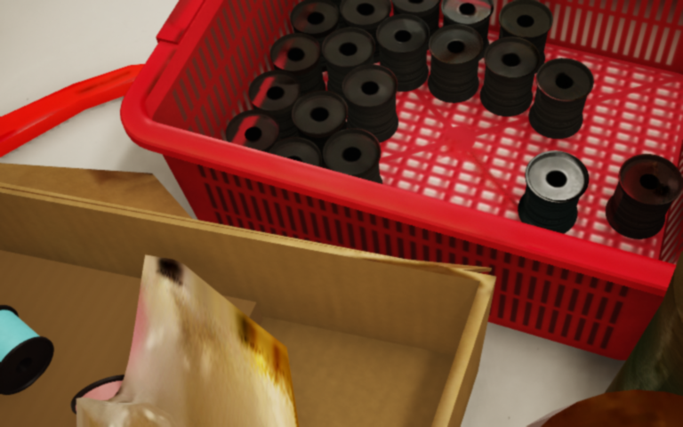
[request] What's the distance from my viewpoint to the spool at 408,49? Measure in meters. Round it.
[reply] 0.45
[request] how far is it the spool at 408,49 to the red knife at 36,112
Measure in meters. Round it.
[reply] 0.22
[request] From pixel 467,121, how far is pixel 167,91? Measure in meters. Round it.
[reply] 0.17
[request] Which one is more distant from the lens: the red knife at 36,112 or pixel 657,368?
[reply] red knife at 36,112
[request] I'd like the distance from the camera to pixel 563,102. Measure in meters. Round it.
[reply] 0.42
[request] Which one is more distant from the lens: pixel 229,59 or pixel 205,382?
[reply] pixel 229,59
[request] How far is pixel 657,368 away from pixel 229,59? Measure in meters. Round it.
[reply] 0.27
